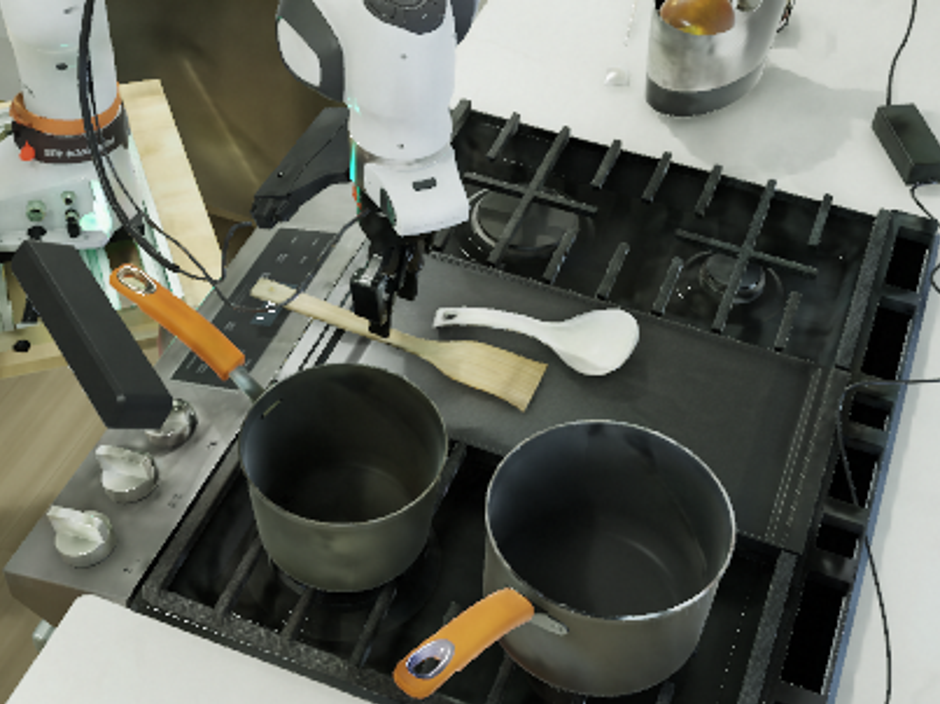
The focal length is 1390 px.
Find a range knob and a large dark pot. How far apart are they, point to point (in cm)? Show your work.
Range knob: at (134, 481), depth ≈ 125.0 cm
Large dark pot: at (558, 586), depth ≈ 115.7 cm
Gap in the image plane ≈ 37.7 cm
Depth gap = 125.0 − 115.7 = 9.3 cm
Distance = √(gap in the image plane² + depth gap²) = √(37.7² + 9.3²) = 38.8 cm
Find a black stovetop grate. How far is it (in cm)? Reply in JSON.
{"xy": [773, 262], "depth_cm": 143.5}
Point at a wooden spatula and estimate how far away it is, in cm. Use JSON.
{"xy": [449, 357], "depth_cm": 133.6}
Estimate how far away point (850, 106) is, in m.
1.68
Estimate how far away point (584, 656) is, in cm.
103.6
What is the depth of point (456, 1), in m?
1.18
